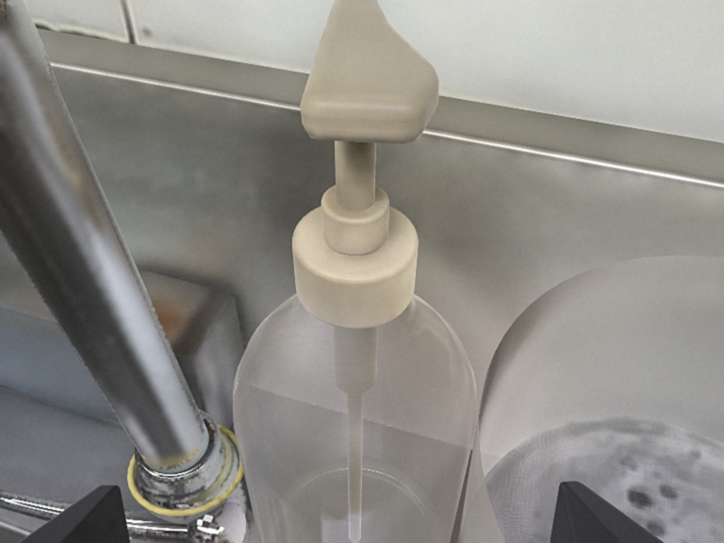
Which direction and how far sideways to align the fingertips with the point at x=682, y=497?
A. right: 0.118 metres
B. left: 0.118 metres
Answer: A
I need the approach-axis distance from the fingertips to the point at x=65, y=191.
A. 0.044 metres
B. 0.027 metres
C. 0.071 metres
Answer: A
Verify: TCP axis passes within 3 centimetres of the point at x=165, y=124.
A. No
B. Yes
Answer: A
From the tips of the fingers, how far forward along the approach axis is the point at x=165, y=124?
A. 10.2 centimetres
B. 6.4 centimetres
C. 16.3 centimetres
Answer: C
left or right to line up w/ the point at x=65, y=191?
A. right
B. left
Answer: B
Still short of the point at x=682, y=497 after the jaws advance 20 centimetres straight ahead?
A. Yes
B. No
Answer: B
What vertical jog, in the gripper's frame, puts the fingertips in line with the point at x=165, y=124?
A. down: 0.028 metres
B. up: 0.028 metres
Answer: B
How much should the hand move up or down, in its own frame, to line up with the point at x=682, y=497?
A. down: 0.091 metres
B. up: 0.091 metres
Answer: A
